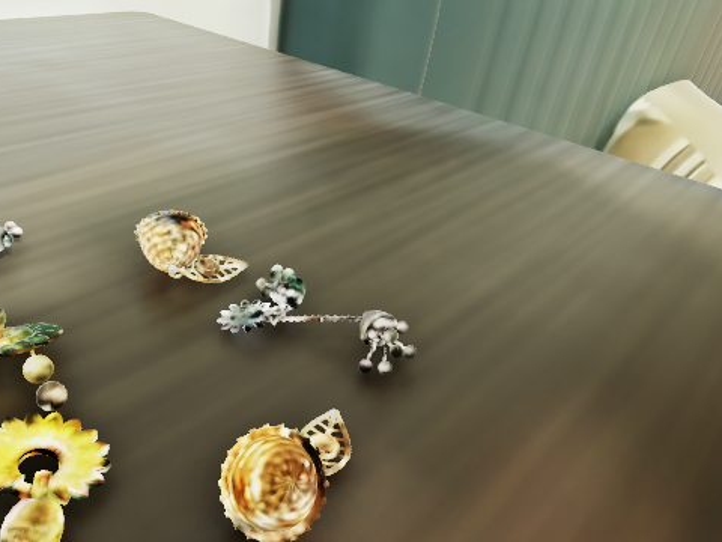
viewer distance to the gold earring near (x=268, y=473) = 133 mm
distance the silver dangling earring near (x=379, y=331) to the gold earring near (x=268, y=473) = 58 mm
farther from camera (pixel (x=623, y=151) vs the silver dangling earring near (x=379, y=331)) = pixel (x=623, y=151)
distance between pixel (x=653, y=152) and pixel (x=646, y=109) = 124 mm
3D dist pixel (x=68, y=438) to pixel (x=670, y=110) = 1167 mm
farthest of pixel (x=256, y=303) and pixel (x=253, y=470) = pixel (x=256, y=303)
